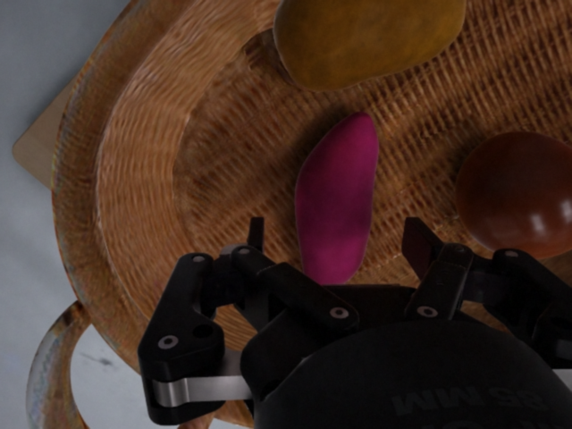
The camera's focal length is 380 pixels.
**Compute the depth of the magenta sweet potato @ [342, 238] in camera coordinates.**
about 21.3 centimeters

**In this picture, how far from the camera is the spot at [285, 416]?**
about 7.4 centimeters

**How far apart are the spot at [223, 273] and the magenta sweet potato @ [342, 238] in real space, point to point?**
about 8.5 centimeters

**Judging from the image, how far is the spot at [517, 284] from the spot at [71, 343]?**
about 20.6 centimeters

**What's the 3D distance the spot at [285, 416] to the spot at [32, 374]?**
about 15.4 centimeters

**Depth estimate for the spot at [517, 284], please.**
about 15.9 centimeters

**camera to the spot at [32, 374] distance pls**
about 17.0 centimeters

